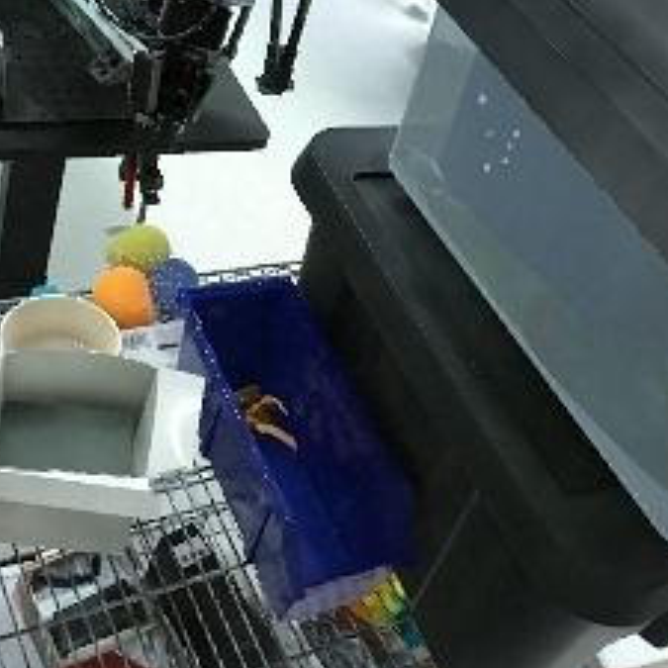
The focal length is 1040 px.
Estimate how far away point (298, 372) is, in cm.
110.8
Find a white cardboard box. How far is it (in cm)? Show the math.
Pixel: (40, 464)
Opposite edges: (58, 548), (82, 350)
Span in pixels = √((82 − 58)² + (548 − 350)²) = 199 px
Actual span ≈ 18.3 cm
Distance from the camera = focal length × actual span ÷ span in pixels = 1040 × 18.3 ÷ 199 = 95.6 cm
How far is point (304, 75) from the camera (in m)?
3.103
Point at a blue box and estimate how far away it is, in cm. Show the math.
Pixel: (357, 515)
Opposite edges: (226, 285), (360, 599)
Span in pixels = √((360 − 226)² + (599 − 285)²) = 341 px
Actual span ≈ 34.1 cm
Distance from the camera = focal length × actual span ÷ span in pixels = 1040 × 34.1 ÷ 341 = 104.0 cm
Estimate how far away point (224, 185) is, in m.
2.618
